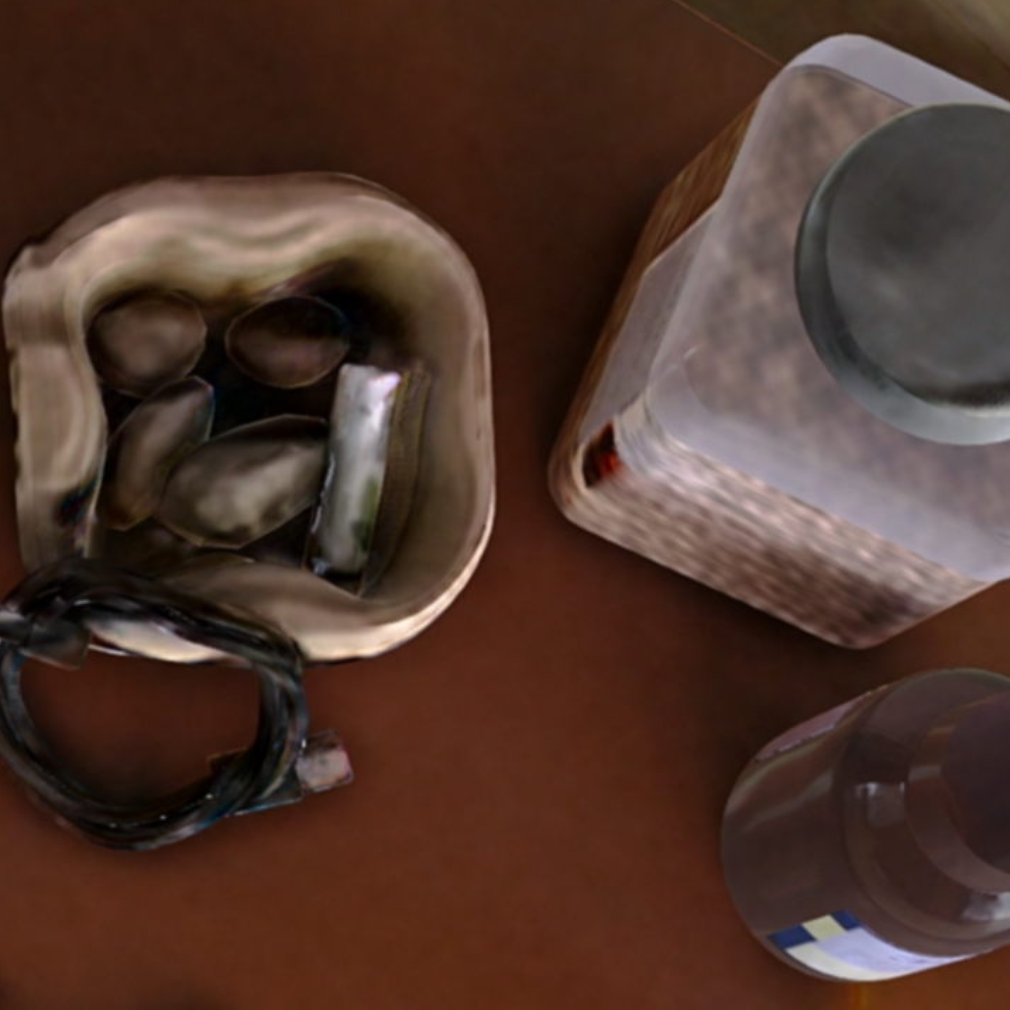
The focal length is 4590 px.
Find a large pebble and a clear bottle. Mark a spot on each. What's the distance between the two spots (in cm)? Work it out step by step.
Large pebble: pixel (223, 469), depth ≈ 104.0 cm
Clear bottle: pixel (892, 804), depth ≈ 98.9 cm
Gap in the image plane ≈ 16.2 cm
Depth gap = 104.0 − 98.9 = 5.1 cm
Total distance = √(gap in the image plane² + depth gap²) = √(16.2² + 5.1²) = 17.0 cm
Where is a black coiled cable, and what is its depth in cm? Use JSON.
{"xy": [62, 799], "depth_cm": 104.6}
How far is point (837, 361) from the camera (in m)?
0.964
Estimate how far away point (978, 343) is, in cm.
96.2
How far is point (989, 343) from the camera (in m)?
0.963
